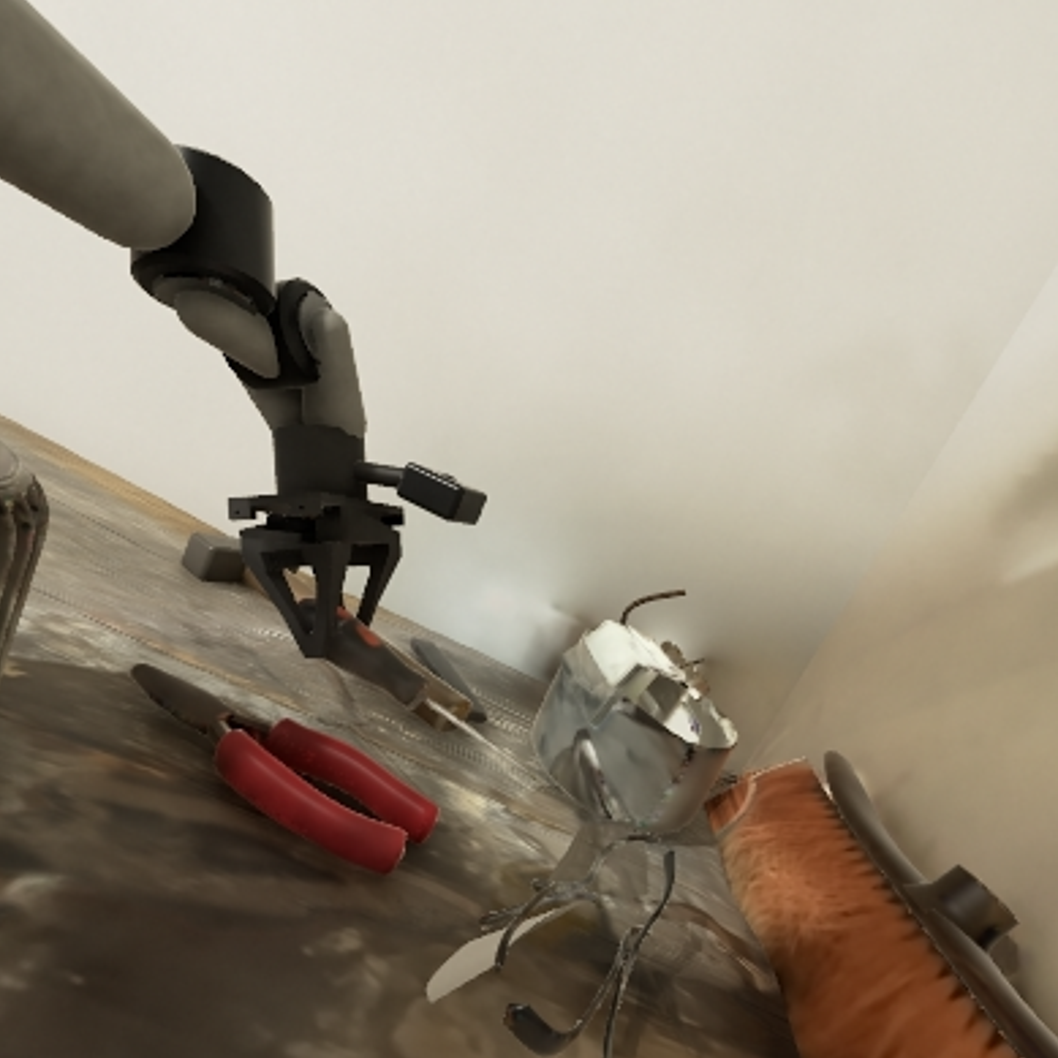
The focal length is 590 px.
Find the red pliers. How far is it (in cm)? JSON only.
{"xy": [349, 836], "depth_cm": 27.9}
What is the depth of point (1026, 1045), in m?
0.229
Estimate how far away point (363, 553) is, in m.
0.413
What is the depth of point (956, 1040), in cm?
24.5
